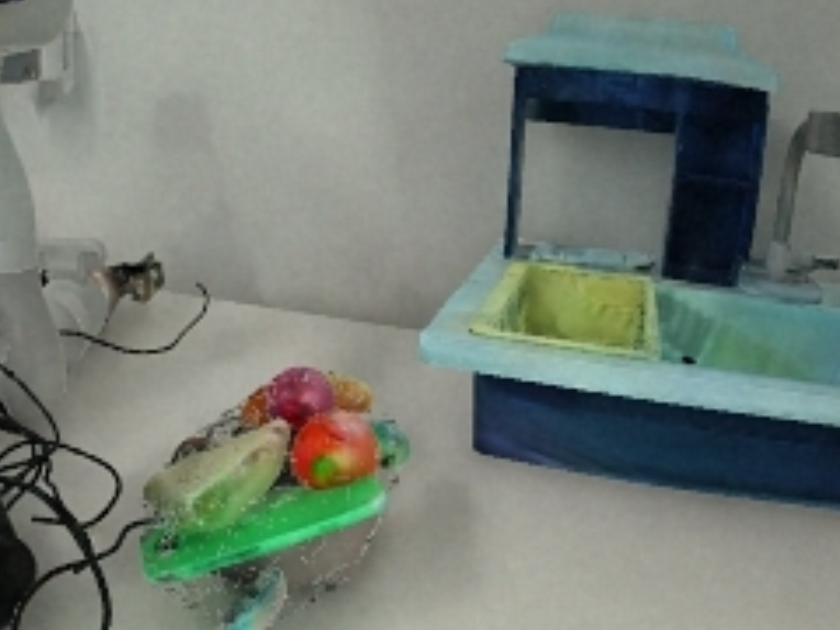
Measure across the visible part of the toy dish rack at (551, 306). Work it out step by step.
Actual size ≈ 12.9 cm
Edges: (490, 296), (657, 320)
Size in pixels = √((657 − 490)² + (320 − 296)²) = 169 px
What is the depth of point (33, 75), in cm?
73.4
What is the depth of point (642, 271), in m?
0.563
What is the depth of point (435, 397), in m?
0.573
